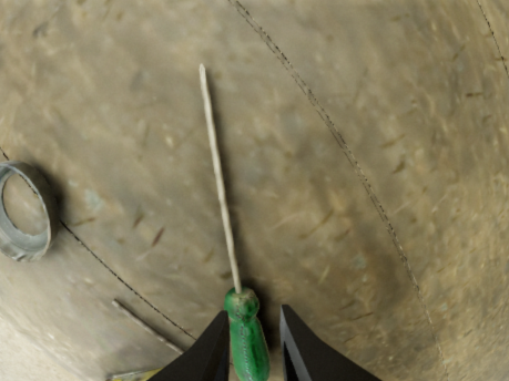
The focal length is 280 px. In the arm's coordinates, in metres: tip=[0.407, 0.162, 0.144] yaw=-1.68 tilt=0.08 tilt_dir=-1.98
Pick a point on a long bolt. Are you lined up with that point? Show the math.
Long bolt: pixel (158, 335)
Where the gripper would land: (245, 251)
Error right in the picture: about -0.064 m
Error up in the picture: about -0.061 m
Picture right, in the arm's axes = (cos(yaw), sin(yaw)) = (cos(-1.68), sin(-1.68)) = (-0.109, -0.994)
Picture up, in the arm's axes = (-sin(yaw), cos(yaw)) = (0.994, -0.109)
Move = error right * picture right + error up * picture up = -0.064 * (-0.109, -0.994) + (-0.061) * (0.994, -0.109) = (-0.054, 0.070) m
Goal = tip + move = (0.407, 0.162) + (-0.054, 0.070) = (0.353, 0.232) m
Length of the move = sqrt((-0.054)^2 + 0.070^2) = 0.088 m
Lined up (within 0.02 m)? 0.088 >= 0.02, so no
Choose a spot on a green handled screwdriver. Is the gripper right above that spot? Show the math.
Green handled screwdriver: pixel (253, 341)
Where the gripper would land: (245, 251)
Error right in the picture: about 0.002 m
Error up in the picture: about -0.054 m
Picture right, in the arm's axes = (cos(yaw), sin(yaw)) = (cos(-1.68), sin(-1.68)) = (-0.109, -0.994)
Picture up, in the arm's axes = (-sin(yaw), cos(yaw)) = (0.994, -0.109)
Move = error right * picture right + error up * picture up = 0.002 * (-0.109, -0.994) + (-0.054) * (0.994, -0.109) = (-0.054, 0.004) m
Goal = tip + move = (0.407, 0.162) + (-0.054, 0.004) = (0.353, 0.166) m
Length of the move = sqrt((-0.054)^2 + 0.004^2) = 0.054 m
Lined up (within 0.02 m)? 0.054 >= 0.02, so no
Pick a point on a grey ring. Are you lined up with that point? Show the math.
Grey ring: pixel (0, 226)
Where the gripper would land: (245, 251)
Error right in the picture: about -0.160 m
Error up in the picture: about 0.030 m
Picture right, in the arm's axes = (cos(yaw), sin(yaw)) = (cos(-1.68), sin(-1.68)) = (-0.109, -0.994)
Picture up, in the arm's axes = (-sin(yaw), cos(yaw)) = (0.994, -0.109)
Move = error right * picture right + error up * picture up = -0.160 * (-0.109, -0.994) + 0.030 * (0.994, -0.109) = (0.047, 0.156) m
Goal = tip + move = (0.407, 0.162) + (0.047, 0.156) = (0.454, 0.318) m
Length of the move = sqrt(0.047^2 + 0.156^2) = 0.163 m
Lined up (within 0.02 m)? 0.163 >= 0.02, so no
